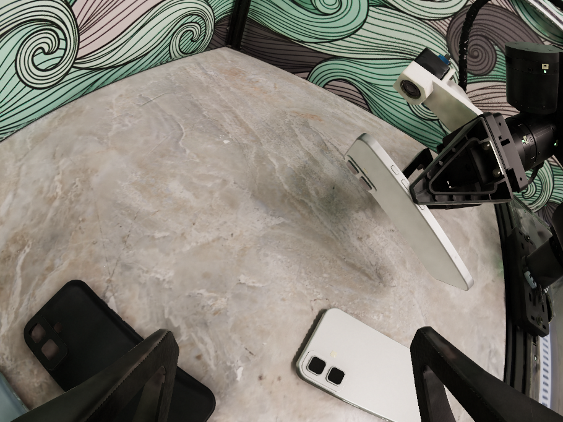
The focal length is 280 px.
Prompt: How distant is the black phone case at [98, 346] from the spot at [140, 45]?
Response: 20.1 inches.

Prompt: At what distance from the camera does the spot at [140, 45] appear?
Response: 16.8 inches.

Prompt: Estimate how far from the lens the black phone case at [98, 346] is.
Response: 6.2 inches.

Prompt: Estimate the depth separation of the spot at [472, 228] relative to the spot at [367, 359].
Response: 7.0 inches.

Prompt: Determine whether the spot at [494, 278] is positioned at a distance of less than 30 inches from the camera.
Response: Yes.

Prompt: Depth check: is the spot at [511, 268] in front of the spot at [29, 396] from the camera's point of view?
Response: No.

